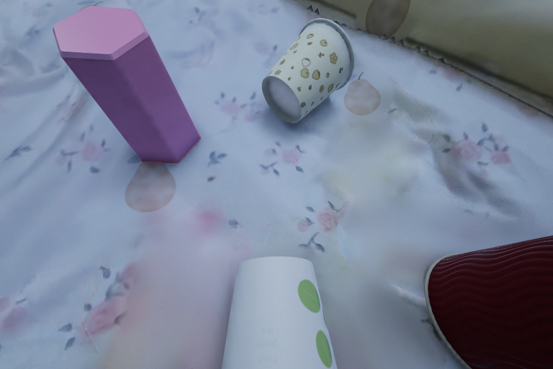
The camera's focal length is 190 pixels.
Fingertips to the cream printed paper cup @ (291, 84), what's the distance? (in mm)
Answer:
198 millimeters
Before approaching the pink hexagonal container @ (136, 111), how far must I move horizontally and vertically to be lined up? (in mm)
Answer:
100 millimeters left, 145 millimeters up
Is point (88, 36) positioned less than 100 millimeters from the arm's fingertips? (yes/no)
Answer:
no
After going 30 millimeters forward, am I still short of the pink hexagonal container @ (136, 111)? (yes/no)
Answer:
yes
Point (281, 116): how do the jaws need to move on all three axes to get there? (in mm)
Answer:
10 millimeters right, 168 millimeters up, 132 millimeters forward
